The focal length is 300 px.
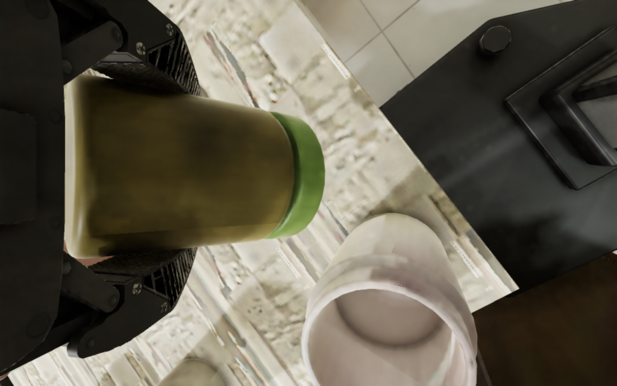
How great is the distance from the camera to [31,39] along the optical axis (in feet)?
0.199

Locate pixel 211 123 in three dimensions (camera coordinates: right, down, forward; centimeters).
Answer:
(-4.5, -3.2, 13.8)

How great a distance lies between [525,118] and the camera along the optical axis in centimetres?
65.0

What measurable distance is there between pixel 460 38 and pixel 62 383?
4.115 feet

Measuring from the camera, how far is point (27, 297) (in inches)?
2.47

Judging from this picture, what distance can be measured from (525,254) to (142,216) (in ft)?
2.789

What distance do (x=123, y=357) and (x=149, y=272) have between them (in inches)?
17.62

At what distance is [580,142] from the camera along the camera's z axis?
0.595 meters

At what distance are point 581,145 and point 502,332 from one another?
0.477 metres

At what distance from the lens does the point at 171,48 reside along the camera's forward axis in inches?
5.25

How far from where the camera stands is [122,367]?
0.459 m

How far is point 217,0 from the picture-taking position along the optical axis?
0.315 meters

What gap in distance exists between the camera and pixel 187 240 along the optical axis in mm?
144

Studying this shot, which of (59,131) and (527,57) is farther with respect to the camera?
(527,57)

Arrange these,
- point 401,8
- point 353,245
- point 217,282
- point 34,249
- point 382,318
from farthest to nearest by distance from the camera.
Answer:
1. point 401,8
2. point 217,282
3. point 382,318
4. point 353,245
5. point 34,249

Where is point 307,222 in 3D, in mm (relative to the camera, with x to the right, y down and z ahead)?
(-1, 18, 186)

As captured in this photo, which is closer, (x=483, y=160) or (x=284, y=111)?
(x=284, y=111)
